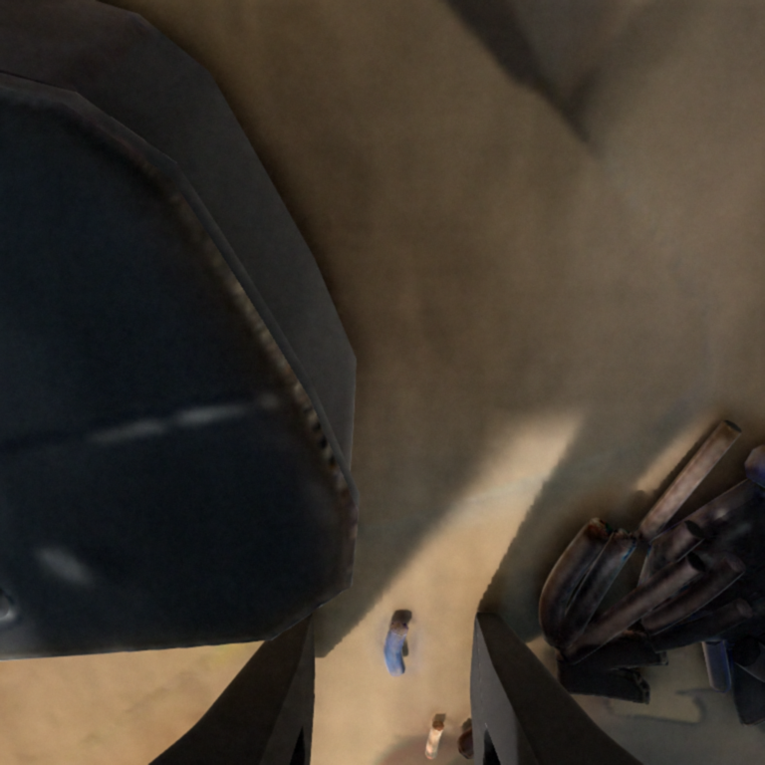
For the TCP to aim directly at point column 123, row 744, the required in-plane correction is 4.3 cm left and 2.7 cm down.
Laterally, point column 21, row 729 lies away from the gripper tips by 5.8 cm left.
Depth-wise, along the approach, point column 123, row 744 lies in front of the fingers by 0.7 cm.
The sideways correction needed to align the end effector with point column 59, row 753 is 5.4 cm left.
